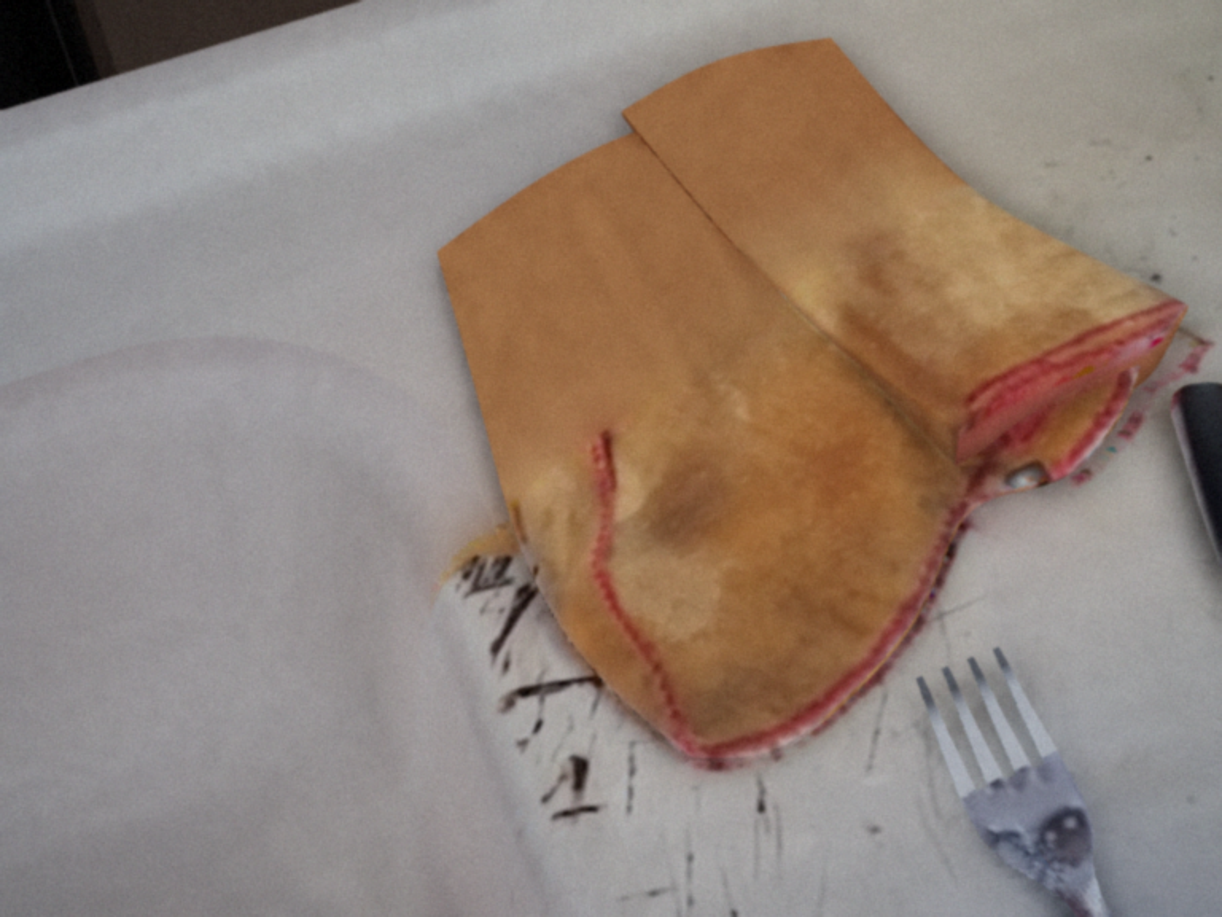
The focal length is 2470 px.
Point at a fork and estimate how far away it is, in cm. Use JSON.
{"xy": [1025, 807], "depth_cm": 46.4}
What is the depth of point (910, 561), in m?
0.497
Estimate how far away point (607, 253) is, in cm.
56.3
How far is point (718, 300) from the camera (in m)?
0.545
